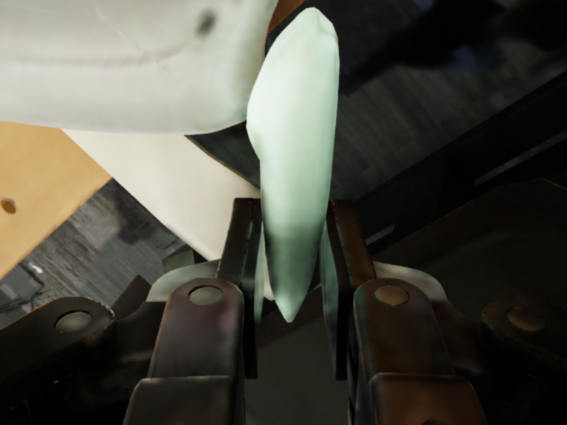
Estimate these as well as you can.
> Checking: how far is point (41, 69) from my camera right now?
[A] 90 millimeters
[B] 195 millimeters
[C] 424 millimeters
A
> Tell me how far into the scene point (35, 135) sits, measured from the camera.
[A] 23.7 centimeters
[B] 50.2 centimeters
A
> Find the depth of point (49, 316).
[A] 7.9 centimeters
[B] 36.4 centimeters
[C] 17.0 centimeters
A
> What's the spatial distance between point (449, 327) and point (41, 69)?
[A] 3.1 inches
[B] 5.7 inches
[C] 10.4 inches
A
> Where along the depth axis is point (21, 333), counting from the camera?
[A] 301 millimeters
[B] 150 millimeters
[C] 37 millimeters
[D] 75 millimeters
D
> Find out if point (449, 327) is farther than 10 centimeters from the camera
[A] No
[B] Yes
A
